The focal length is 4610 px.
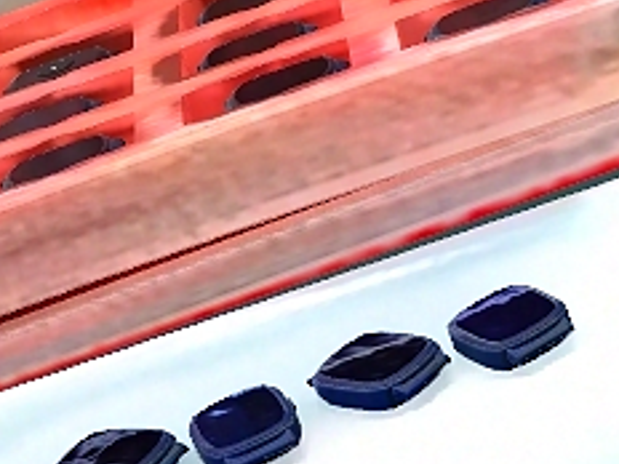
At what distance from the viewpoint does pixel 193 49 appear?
2.105m

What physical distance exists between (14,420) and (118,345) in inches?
2.40

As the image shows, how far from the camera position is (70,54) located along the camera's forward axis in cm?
217.3

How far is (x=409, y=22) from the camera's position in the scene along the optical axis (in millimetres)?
2028

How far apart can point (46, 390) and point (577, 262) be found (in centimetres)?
24.1

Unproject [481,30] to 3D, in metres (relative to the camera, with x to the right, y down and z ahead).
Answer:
(0.074, -0.086, 1.968)

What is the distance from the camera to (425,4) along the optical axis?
2.033m

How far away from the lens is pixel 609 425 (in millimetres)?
1772

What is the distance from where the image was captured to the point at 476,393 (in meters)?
1.836

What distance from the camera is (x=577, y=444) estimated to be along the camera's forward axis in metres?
1.768

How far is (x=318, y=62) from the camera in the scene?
2014 millimetres

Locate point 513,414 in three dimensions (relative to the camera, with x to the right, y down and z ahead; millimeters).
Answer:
(80, 72, 1808)

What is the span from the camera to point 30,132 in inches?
81.12

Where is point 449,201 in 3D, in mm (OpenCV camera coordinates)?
(60, -13, 1980)

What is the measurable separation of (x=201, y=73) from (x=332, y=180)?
110 millimetres
